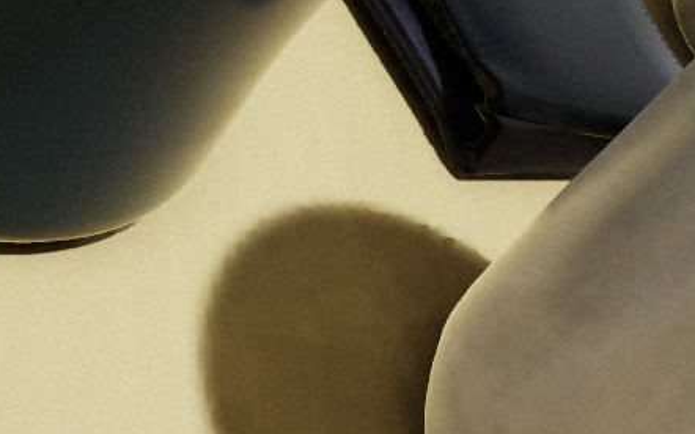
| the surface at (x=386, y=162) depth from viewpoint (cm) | 26.5 |
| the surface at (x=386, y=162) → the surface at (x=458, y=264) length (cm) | 2.5 |
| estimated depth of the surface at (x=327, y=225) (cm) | 24.3 |
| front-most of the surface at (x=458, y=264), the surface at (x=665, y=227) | surface at (x=665, y=227) |
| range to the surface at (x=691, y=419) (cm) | 17.3 |
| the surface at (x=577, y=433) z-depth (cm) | 18.6 |
